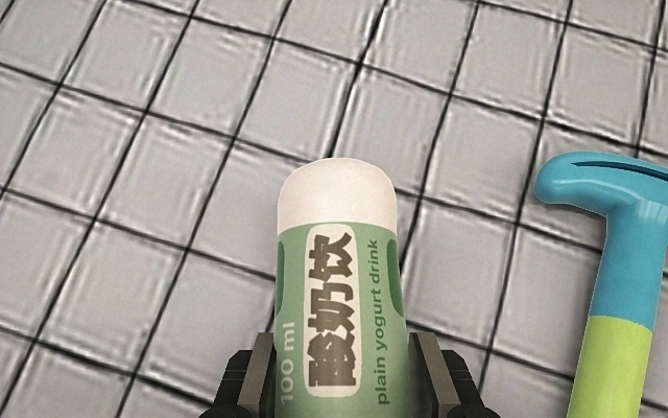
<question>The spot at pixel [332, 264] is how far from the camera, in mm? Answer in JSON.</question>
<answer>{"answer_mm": 146}</answer>
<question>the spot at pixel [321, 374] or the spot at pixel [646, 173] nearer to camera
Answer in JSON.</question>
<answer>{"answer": "spot at pixel [321, 374]"}</answer>
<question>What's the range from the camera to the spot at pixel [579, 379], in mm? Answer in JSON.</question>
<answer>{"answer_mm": 184}</answer>
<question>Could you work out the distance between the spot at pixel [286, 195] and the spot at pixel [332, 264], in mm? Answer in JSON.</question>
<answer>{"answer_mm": 27}</answer>
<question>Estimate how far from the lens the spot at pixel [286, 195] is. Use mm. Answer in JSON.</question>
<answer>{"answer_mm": 160}</answer>
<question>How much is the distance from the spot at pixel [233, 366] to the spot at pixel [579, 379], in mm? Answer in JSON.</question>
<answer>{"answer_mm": 115}</answer>
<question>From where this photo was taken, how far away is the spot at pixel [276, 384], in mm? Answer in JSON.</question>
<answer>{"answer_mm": 145}</answer>
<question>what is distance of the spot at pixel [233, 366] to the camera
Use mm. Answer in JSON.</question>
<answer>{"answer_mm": 149}</answer>
